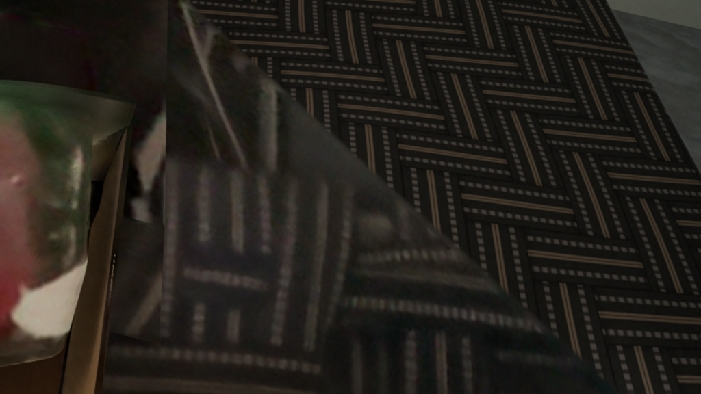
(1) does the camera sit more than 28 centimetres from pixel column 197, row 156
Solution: Yes
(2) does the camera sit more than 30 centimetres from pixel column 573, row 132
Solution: Yes
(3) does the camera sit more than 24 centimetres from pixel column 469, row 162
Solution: Yes
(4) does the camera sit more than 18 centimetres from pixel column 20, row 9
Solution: Yes
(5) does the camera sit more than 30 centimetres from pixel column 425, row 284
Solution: Yes
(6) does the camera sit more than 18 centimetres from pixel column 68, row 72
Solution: Yes
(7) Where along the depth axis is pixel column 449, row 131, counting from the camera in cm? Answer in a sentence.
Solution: I'd say 62.1 centimetres.
